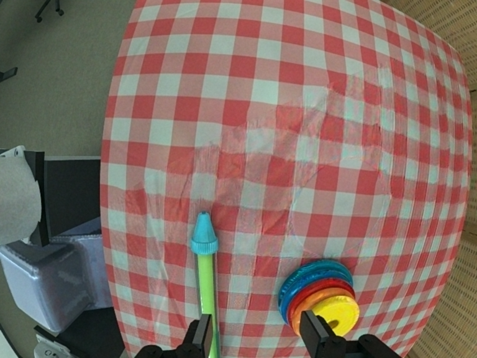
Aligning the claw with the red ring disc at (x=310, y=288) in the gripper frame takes 2.9 inches right and 0.9 inches down.
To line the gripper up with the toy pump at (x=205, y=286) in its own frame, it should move 2.1 inches left and 0.8 inches down.
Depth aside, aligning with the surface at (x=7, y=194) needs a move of 14.3 inches left and 3.3 inches up.
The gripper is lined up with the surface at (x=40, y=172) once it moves 13.9 inches left and 4.9 inches up.
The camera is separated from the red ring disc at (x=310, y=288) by 8.6 inches.
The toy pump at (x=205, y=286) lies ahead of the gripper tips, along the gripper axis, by 4.3 inches.
